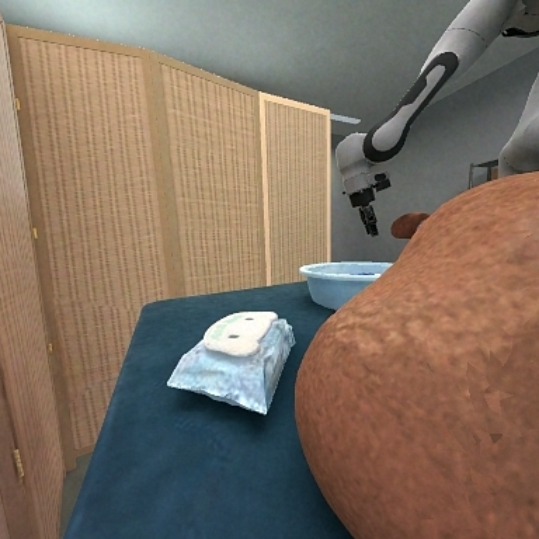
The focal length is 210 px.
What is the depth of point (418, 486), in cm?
7.2
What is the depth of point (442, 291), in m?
0.090
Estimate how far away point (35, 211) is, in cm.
78.1
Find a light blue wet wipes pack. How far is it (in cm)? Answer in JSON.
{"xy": [236, 351], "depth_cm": 21.3}
